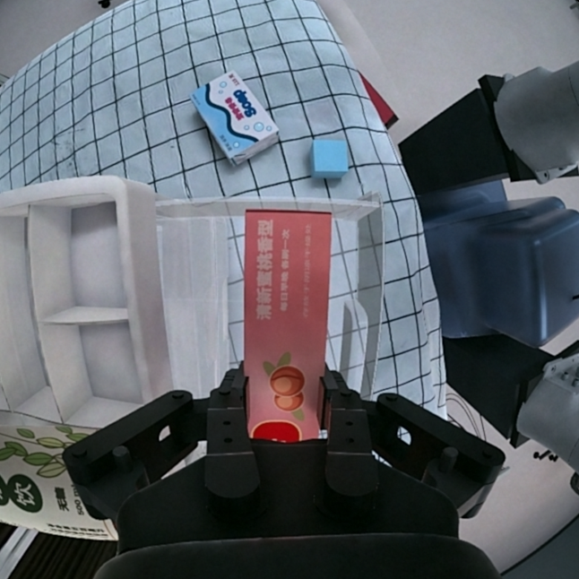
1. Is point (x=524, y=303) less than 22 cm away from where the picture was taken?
Nope
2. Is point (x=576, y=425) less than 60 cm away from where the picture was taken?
Yep
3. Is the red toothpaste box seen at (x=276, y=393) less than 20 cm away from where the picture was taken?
Yep
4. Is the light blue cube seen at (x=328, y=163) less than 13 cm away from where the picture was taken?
Nope
